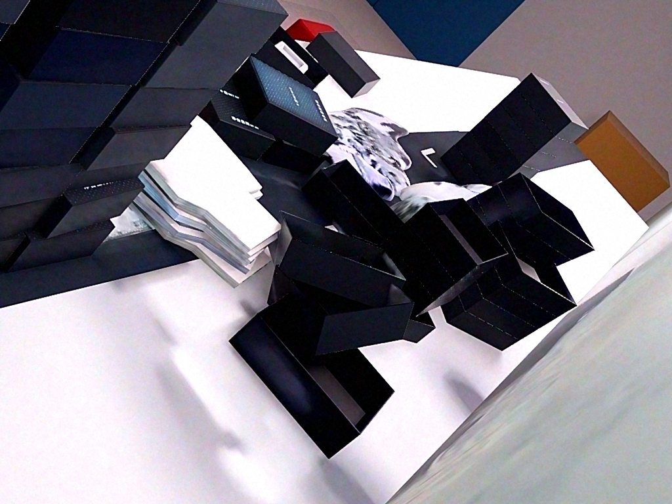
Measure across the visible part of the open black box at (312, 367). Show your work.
True span ≈ 20.2 cm
Edges: (263, 309), (365, 429)
Span in the image = sqrt((365 - 263)^2 + (429 - 309)^2) = 157 px
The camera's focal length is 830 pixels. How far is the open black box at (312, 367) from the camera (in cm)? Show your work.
Distance = focal length * true span / span in the image = 830 * 20.2 / 157 = 106.8 cm
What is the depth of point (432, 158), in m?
2.15
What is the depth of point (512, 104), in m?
2.09
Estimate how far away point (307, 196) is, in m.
1.49
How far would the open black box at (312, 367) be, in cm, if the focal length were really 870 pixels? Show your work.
Distance = focal length * true span / span in the image = 870 * 20.2 / 157 = 111.9 cm
